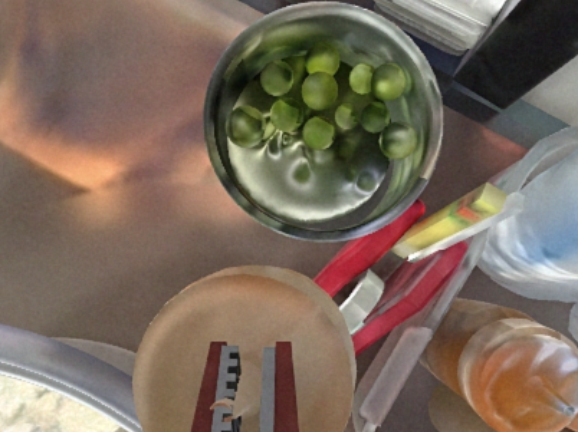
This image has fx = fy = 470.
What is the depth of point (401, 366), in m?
0.303
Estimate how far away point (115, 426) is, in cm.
39.7
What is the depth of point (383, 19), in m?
0.308
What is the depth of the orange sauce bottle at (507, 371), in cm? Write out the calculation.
Physical size ≈ 6.3 cm
Edge pixels: (480, 417), (537, 321)
Size in pixels = √((537 − 480)² + (417 − 321)²) = 112 px
Depth = focal length × physical size / size in pixels = 470 × 6.3 / 112 = 26.4 cm
